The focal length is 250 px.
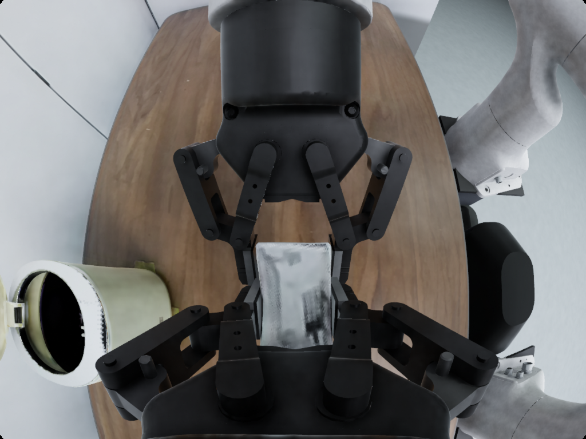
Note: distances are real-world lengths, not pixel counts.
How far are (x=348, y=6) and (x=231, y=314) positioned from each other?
0.147m

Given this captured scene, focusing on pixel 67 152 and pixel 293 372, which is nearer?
pixel 293 372

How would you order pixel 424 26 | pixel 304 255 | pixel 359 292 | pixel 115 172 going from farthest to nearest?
pixel 424 26 → pixel 115 172 → pixel 359 292 → pixel 304 255

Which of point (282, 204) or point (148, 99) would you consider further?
point (148, 99)

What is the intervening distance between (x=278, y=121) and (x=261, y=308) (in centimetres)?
9.7

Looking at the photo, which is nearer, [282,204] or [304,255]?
[304,255]

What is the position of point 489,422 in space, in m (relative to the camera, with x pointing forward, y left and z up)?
(0.212, -0.310, -0.321)

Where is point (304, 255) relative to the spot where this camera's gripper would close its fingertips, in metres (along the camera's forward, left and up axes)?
(-0.017, -0.004, 0.027)

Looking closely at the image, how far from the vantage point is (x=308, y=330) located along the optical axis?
0.394 ft

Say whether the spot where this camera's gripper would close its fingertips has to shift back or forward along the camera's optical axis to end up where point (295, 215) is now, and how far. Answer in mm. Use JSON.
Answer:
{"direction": "forward", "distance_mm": 167}

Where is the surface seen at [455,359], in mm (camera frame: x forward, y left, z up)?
(61, -53, -46)

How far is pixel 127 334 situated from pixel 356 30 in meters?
0.285

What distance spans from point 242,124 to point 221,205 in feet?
0.199

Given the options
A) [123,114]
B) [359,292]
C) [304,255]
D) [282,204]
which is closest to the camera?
[304,255]

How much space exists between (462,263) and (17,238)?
67.2cm

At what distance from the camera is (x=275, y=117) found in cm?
12.1

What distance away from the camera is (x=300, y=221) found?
311mm

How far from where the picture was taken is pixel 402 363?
0.283 feet

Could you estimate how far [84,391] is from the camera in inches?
11.75

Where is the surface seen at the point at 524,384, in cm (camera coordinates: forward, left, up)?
(21.7, -37.8, -27.0)

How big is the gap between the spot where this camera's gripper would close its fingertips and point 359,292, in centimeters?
16.7

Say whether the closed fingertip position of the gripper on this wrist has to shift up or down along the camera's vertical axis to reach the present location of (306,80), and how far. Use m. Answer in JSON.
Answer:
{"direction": "up", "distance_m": 0.102}

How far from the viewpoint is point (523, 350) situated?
0.996 feet

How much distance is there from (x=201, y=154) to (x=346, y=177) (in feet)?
0.747

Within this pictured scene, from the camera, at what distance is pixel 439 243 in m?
0.300

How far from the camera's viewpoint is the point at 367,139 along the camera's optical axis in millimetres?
127

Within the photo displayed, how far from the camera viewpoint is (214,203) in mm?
161
